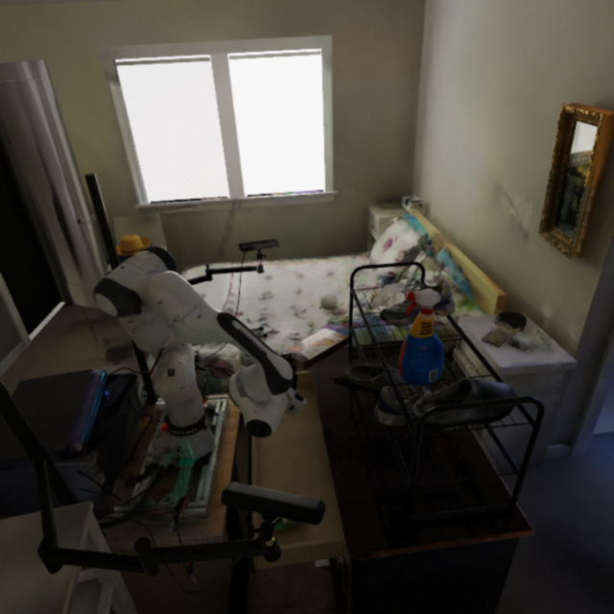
Report the depth value at the spot at pixel (191, 436). roughly 1.32 m
Now find how far the black metal shoe rack at (455, 407) is from the book at (312, 349). roughly 0.56 m
Which is nearest the camera out of the blue cleaner spray bottle at (413, 363) and the black metal shoe rack at (455, 407)? the black metal shoe rack
Depth-wise, which is further back, the spot at pixel (538, 484) or the spot at pixel (471, 297)? the spot at pixel (471, 297)
Tell me the distance between the camera and the book at (312, 349). roughly 1.37 m
Quick check: how far is the blue cleaner spray bottle at (413, 363) from the spot at pixel (191, 436)? roughly 0.74 m
